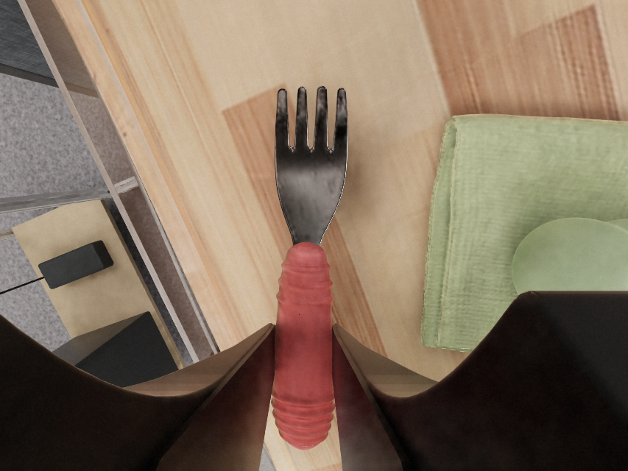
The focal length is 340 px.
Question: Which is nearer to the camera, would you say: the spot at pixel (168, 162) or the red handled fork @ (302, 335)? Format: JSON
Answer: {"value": "red handled fork @ (302, 335)"}

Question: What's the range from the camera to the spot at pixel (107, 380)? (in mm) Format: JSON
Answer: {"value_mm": 591}

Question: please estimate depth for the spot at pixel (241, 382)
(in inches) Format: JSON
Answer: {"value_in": 2.9}

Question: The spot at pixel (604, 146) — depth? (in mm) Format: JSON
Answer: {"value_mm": 129}

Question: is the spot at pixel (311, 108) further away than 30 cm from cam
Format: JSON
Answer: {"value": false}

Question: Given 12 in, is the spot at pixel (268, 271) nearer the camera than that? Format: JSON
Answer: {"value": true}

